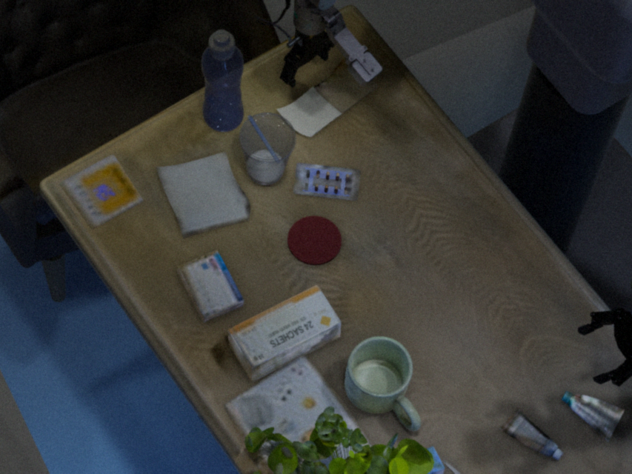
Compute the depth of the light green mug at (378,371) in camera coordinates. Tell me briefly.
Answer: Looks like 295 cm.
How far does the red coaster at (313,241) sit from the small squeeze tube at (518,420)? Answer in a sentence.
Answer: I get 44 cm.
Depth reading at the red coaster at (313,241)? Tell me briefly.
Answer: Somewhere near 305 cm.
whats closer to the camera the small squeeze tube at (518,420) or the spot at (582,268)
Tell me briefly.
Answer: Closer: the small squeeze tube at (518,420)
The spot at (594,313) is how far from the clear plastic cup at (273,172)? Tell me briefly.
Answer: Straight line: 63 cm.
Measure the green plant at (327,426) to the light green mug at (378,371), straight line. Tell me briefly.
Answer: About 26 cm apart.
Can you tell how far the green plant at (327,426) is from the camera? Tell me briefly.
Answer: 271 cm or so.
